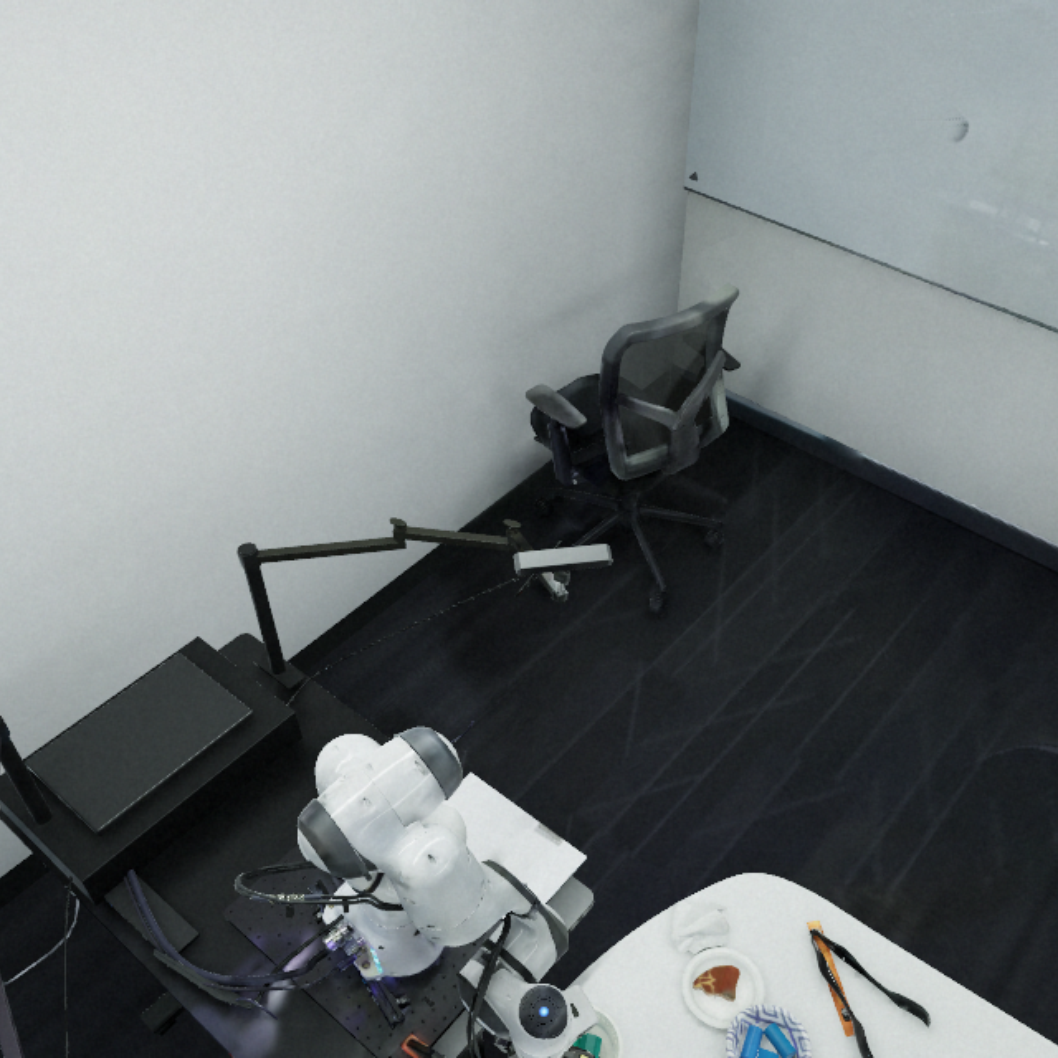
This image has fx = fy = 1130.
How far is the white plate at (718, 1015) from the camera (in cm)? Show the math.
Real size: about 15.1 cm
Opposite edges: (689, 1007), (753, 962)
Size in pixels = sqrt((753 - 689)^2 + (1007 - 962)^2) = 78 px
Distance from the camera = focal length * real size / size in pixels = 1130 * 15.1 / 78 = 218.8 cm
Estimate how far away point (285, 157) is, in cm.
260.4
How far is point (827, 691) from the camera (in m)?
3.58
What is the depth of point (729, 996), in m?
2.08
